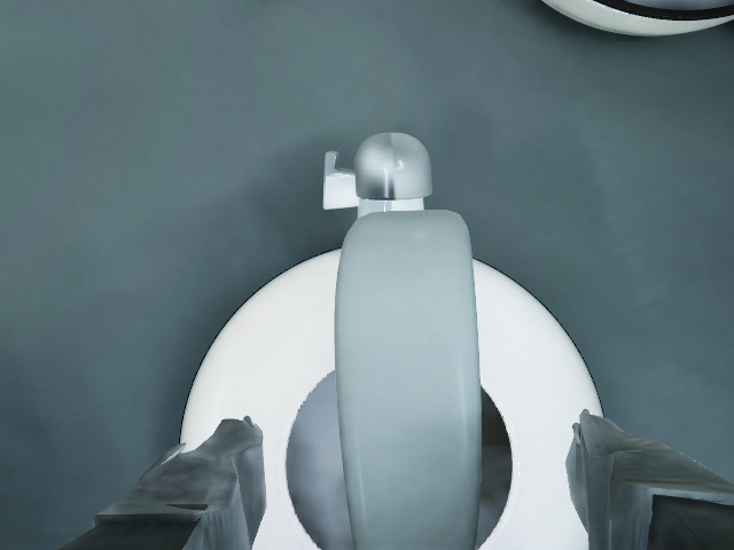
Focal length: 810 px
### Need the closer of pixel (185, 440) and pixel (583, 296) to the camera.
pixel (185, 440)

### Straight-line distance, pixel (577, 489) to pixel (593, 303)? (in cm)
15

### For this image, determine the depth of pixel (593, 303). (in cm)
26

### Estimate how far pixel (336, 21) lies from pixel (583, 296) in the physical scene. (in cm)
12

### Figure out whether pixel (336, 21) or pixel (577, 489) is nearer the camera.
pixel (577, 489)

